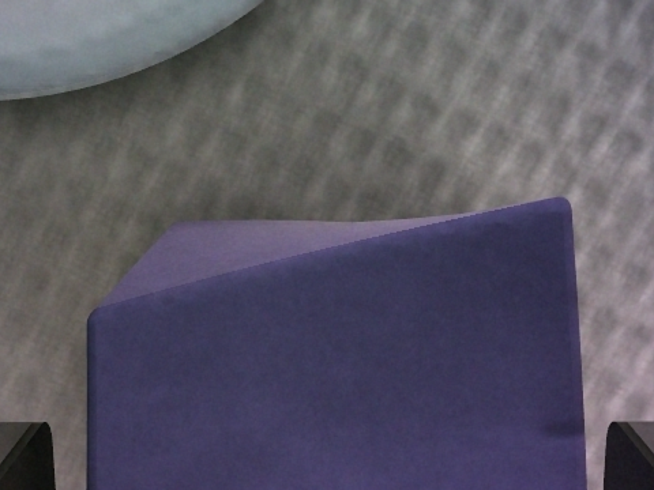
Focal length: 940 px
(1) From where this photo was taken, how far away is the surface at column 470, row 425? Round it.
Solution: 12 cm
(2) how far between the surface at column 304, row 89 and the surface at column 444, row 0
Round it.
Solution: 3 cm
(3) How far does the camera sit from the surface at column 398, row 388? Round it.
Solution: 12 cm
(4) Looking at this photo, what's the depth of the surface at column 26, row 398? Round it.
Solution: 20 cm
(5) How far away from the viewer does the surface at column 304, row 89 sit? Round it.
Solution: 18 cm
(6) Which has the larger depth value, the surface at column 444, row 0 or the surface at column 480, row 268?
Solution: The surface at column 444, row 0
